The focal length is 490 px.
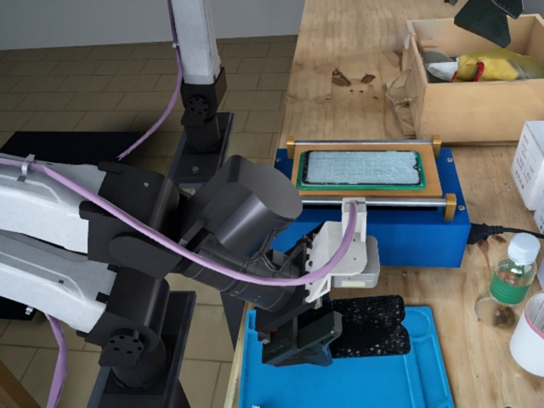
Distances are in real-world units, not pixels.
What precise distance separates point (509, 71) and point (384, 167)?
35.8 centimetres

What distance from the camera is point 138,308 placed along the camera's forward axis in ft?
1.60

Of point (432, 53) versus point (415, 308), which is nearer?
point (415, 308)

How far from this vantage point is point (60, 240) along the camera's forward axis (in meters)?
0.40

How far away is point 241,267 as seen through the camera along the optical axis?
1.442 ft

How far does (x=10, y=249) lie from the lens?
1.496 ft

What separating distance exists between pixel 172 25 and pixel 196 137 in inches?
7.75

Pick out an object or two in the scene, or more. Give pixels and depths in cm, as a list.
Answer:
- small clear bottle (517, 276): 58.9 cm

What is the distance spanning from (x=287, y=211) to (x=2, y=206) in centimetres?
22.5

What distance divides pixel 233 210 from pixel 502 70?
2.180 ft

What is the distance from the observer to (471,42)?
1.03 m

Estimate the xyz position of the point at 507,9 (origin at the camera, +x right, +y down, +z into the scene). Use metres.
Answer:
(0.261, -0.215, 0.543)

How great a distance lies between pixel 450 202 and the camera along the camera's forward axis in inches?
24.03

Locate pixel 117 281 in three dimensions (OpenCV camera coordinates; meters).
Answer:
(-0.155, 0.078, 0.493)

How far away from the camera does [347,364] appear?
588mm

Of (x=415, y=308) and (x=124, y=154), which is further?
(x=124, y=154)

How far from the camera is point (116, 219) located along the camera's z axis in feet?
1.26

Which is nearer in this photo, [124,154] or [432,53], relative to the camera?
[124,154]
